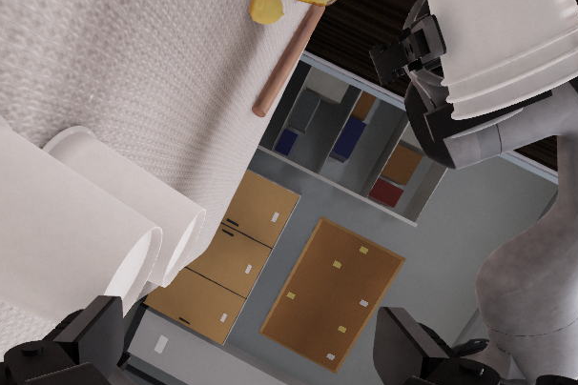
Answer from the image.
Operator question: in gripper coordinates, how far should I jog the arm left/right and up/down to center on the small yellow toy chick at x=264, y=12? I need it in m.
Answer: right: 0.013 meters and up: 0.189 meters
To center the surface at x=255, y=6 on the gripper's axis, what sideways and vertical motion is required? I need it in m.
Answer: right: 0.003 meters and up: 0.195 meters
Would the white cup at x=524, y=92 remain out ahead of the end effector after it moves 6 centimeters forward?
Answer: yes
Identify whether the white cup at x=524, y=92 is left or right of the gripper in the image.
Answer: right
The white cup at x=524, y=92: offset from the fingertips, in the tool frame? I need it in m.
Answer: right: 0.143 meters, up: 0.086 meters and forward: 0.102 meters
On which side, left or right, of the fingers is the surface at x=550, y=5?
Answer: right
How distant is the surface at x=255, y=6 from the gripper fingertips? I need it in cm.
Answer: 39.0 centimeters
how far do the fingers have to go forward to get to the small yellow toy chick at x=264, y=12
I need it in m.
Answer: 0.337 meters
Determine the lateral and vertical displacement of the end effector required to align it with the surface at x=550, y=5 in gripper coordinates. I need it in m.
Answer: right: 0.148 meters and up: 0.127 meters
